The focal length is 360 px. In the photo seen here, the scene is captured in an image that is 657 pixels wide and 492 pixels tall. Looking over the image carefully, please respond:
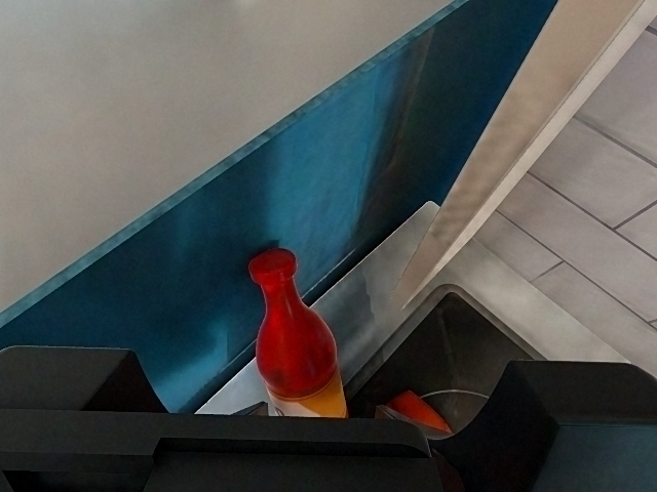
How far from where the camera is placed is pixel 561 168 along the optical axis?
0.17m

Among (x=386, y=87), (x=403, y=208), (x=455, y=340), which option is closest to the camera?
(x=386, y=87)

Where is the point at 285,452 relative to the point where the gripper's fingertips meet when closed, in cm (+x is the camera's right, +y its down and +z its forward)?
(-0.2, -4.8, -11.4)

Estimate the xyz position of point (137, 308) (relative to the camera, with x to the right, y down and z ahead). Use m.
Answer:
(-0.054, 0.018, 0.102)

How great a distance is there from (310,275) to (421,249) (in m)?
0.07

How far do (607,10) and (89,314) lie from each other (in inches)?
4.82

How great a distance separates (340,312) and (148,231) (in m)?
0.15

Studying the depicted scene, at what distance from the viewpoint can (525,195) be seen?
0.19 meters

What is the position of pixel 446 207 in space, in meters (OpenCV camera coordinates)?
(0.041, -0.013, 0.126)

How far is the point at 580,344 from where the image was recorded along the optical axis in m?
0.21

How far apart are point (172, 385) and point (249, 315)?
0.05m

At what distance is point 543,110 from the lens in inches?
3.09

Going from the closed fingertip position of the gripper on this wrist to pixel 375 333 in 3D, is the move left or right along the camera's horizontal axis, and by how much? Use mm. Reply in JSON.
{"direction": "right", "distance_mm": 31}

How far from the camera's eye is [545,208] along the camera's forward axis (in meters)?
0.18

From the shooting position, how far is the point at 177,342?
0.450 ft

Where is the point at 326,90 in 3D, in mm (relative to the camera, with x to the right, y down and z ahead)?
(-1, -51, 119)

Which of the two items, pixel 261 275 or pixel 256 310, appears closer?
pixel 261 275

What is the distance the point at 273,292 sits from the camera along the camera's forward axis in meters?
0.13

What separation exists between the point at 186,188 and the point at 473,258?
0.19 metres

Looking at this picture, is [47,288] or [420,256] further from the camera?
[420,256]

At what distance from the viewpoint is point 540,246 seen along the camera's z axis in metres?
0.20

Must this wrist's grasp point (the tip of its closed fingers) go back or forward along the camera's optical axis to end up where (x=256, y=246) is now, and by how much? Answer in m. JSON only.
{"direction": "back", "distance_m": 0.022}

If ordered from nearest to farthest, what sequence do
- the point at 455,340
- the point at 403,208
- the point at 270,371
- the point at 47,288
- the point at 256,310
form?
the point at 47,288 → the point at 270,371 → the point at 256,310 → the point at 455,340 → the point at 403,208

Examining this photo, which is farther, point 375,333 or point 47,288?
point 375,333

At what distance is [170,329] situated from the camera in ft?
0.41

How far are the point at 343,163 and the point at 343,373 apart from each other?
4.86 inches

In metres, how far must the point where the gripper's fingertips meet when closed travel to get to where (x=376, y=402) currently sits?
0.05
